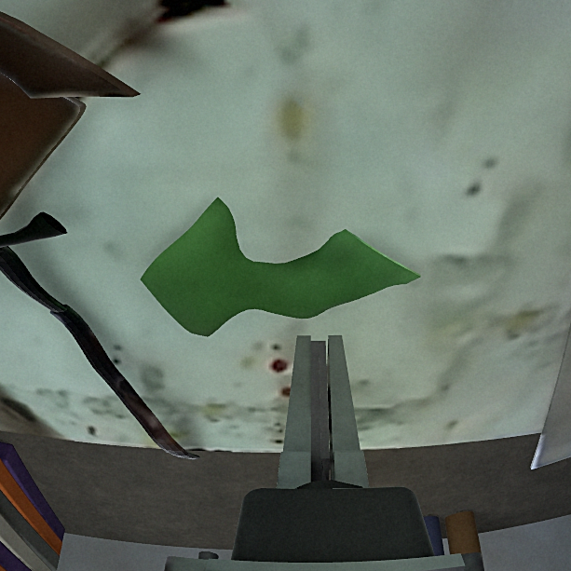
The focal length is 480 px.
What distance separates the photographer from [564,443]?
0.268 metres

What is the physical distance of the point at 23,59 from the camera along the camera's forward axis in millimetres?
72

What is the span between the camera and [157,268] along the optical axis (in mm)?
172

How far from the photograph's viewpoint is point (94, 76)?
0.078 meters

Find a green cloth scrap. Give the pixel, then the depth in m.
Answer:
(208, 291), 0.178 m

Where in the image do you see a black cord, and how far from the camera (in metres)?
(154, 425), 0.205 metres

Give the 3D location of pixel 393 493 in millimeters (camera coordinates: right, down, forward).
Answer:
(14, 28, 58)

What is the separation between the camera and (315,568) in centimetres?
4.4

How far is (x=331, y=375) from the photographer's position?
0.127 meters

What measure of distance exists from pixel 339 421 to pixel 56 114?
4.48 inches

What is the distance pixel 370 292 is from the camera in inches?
7.30

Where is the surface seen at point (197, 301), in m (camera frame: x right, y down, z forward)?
(-0.034, 0.006, 0.181)

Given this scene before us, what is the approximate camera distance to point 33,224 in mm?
139
